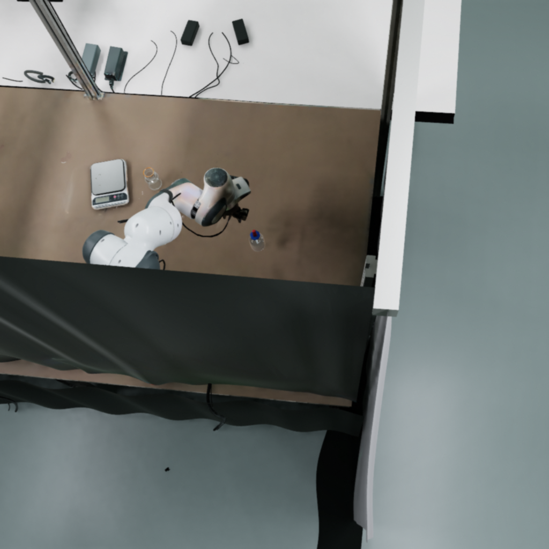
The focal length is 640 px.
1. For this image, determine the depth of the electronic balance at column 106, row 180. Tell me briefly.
Maybe 2.55 meters.
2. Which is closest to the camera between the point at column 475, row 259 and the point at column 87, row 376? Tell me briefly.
Should be the point at column 87, row 376.
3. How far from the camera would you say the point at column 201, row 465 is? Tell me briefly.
Its depth is about 2.88 meters.
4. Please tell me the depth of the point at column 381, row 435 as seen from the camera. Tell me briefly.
2.85 meters or so.
